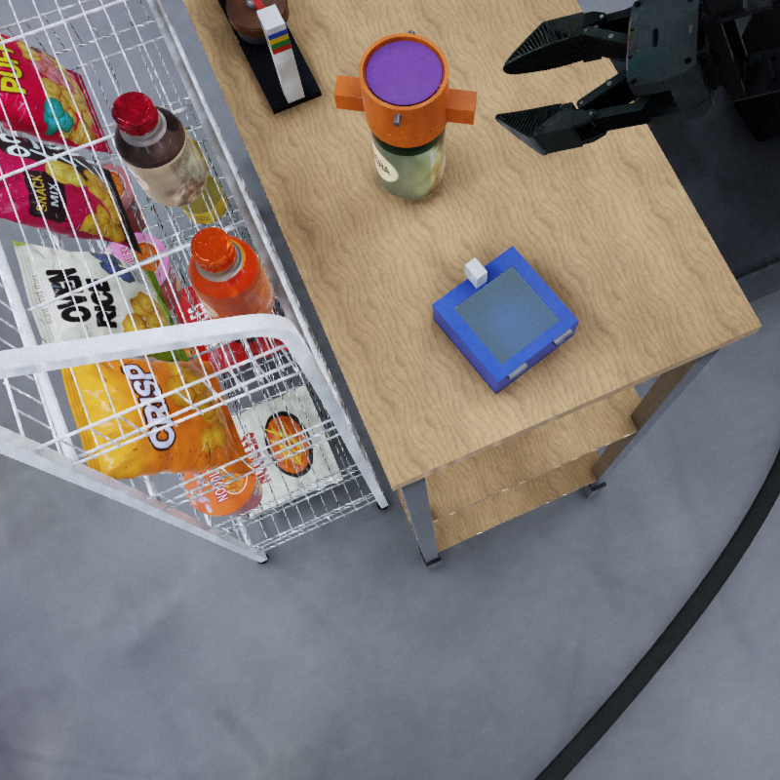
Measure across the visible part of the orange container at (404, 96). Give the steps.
True size ≈ 9.1 cm
Edges: (364, 52), (439, 134)
Apparent size = √((439 − 364)² + (134 − 52)²) = 111 px
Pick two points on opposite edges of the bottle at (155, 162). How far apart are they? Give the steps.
True size ≈ 6.6 cm
Edges: (133, 175), (192, 142)
Apparent size = √((192 − 133)² + (175 − 142)²) = 68 px
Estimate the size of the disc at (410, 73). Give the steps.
True size ≈ 6.3 cm
Edges: (365, 73), (442, 73)
Apparent size = 442 − 365 = 77 px
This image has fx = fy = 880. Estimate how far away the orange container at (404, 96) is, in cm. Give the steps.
Depth = focal length × true size ÷ apparent size = 880 × 9.1 ÷ 111 = 72.1 cm
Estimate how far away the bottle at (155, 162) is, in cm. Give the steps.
Depth = focal length × true size ÷ apparent size = 880 × 6.6 ÷ 68 = 85.4 cm
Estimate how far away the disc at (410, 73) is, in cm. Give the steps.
Depth = focal length × true size ÷ apparent size = 880 × 6.3 ÷ 77 = 72.0 cm
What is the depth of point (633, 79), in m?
0.654
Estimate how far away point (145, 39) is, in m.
1.985
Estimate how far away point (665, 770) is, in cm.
158.4
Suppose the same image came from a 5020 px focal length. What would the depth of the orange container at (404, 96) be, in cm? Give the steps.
Depth = focal length × true size ÷ apparent size = 5020 × 9.1 ÷ 111 = 411.5 cm
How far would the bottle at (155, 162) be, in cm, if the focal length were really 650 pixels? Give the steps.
Depth = focal length × true size ÷ apparent size = 650 × 6.6 ÷ 68 = 63.1 cm
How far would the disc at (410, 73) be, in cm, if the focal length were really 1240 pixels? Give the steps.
Depth = focal length × true size ÷ apparent size = 1240 × 6.3 ÷ 77 = 101.5 cm
